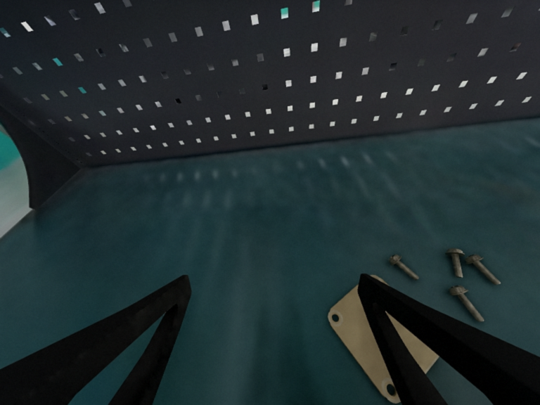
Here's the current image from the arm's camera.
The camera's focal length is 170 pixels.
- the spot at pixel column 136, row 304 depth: 6.9 cm.
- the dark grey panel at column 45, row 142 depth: 36.2 cm.
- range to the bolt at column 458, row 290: 15.4 cm.
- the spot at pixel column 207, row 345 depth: 16.6 cm.
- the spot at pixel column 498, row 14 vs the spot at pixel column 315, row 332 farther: The spot at pixel column 498, row 14.
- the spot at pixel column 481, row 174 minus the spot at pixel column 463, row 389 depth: 11.3 cm.
